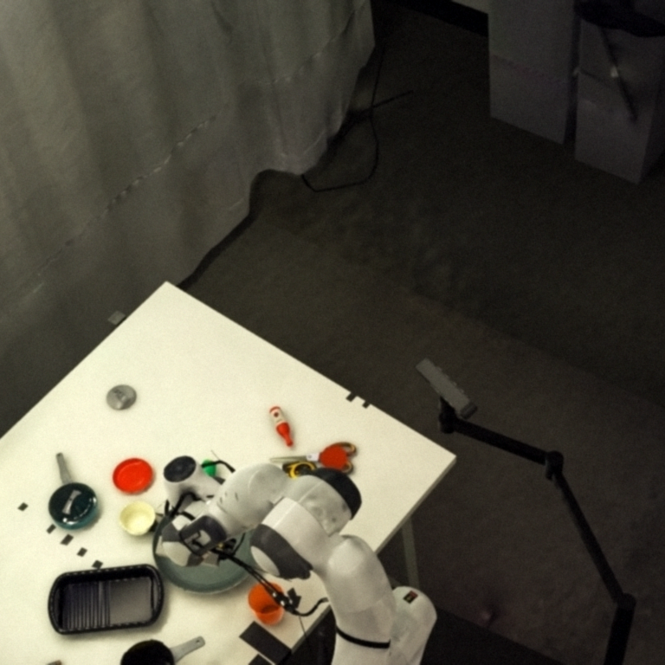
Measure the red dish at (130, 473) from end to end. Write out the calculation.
Actual span ≈ 9.4 cm
Edges: (112, 475), (152, 475)
Apparent span = 152 - 112 = 40 px
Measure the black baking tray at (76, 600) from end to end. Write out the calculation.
Actual span ≈ 26.0 cm
Edges: (47, 605), (164, 593)
Apparent span = sqrt((164 - 47)^2 + (605 - 593)^2) = 118 px
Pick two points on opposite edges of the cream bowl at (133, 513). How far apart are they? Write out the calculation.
Actual span ≈ 7.7 cm
Edges: (128, 532), (145, 503)
Apparent span = sqrt((145 - 128)^2 + (532 - 503)^2) = 34 px
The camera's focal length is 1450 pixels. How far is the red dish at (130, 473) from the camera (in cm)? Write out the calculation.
Depth = focal length * actual span / apparent span = 1450 * 9.4 / 40 = 340.8 cm
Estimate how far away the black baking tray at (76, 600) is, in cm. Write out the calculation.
Depth = focal length * actual span / apparent span = 1450 * 26.0 / 118 = 319.5 cm
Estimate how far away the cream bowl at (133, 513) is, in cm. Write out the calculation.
Depth = focal length * actual span / apparent span = 1450 * 7.7 / 34 = 328.4 cm
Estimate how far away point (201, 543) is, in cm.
271.2
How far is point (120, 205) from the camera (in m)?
4.279
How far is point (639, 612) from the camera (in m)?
3.886
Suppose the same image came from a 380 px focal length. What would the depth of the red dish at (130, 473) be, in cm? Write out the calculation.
Depth = focal length * actual span / apparent span = 380 * 9.4 / 40 = 89.3 cm
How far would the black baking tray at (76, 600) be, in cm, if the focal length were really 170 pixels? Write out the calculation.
Depth = focal length * actual span / apparent span = 170 * 26.0 / 118 = 37.5 cm
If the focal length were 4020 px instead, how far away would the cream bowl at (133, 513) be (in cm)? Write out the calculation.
Depth = focal length * actual span / apparent span = 4020 * 7.7 / 34 = 910.4 cm
